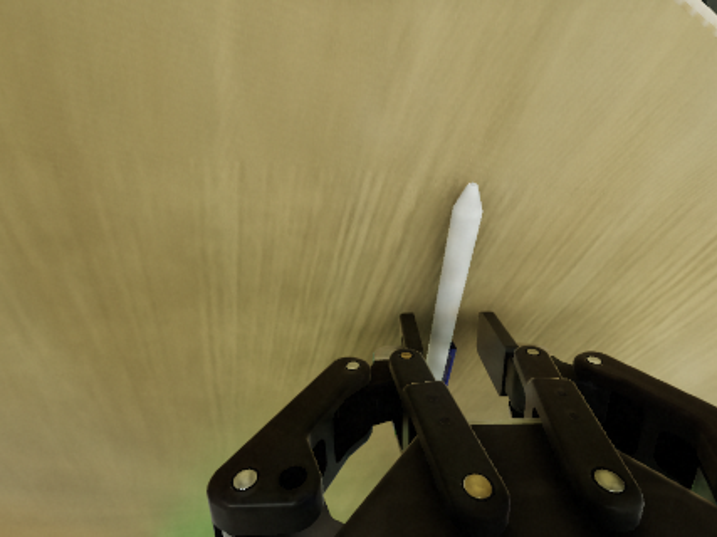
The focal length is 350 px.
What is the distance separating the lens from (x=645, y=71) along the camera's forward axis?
94 mm

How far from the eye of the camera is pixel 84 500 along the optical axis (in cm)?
35.6

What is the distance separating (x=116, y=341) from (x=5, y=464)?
218 mm

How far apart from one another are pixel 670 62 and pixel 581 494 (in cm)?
11.4

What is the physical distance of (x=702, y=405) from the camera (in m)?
0.087

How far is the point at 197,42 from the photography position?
0.316 feet

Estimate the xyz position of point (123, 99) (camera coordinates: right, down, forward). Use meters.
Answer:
(-0.067, -0.049, 0.107)

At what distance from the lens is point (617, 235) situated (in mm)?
131

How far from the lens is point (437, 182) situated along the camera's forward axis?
0.392 feet

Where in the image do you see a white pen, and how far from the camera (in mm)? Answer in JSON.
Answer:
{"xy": [462, 257], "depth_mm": 127}

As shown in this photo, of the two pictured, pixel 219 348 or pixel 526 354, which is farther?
pixel 219 348

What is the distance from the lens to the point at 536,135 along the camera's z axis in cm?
10.7

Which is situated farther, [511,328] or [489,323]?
[511,328]

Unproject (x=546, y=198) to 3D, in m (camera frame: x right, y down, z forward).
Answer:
(0.068, -0.025, 0.122)

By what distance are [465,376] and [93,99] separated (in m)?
0.201

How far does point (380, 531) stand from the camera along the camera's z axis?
66mm

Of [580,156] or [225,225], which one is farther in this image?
[225,225]

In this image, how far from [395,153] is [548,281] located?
3.55 inches
